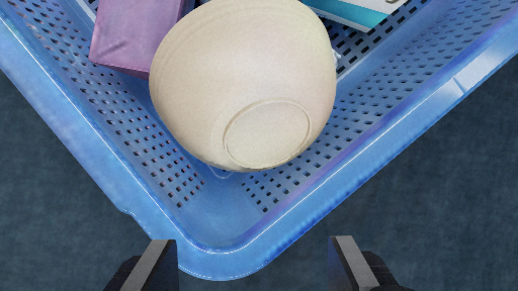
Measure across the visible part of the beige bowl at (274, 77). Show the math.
Actual size ≈ 10.8 cm
Edge pixels: (148, 86), (335, 86)
Size in pixels = 335 - 148 = 187 px
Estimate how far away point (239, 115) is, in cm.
24.9
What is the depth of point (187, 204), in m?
0.27
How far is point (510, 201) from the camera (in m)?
0.37
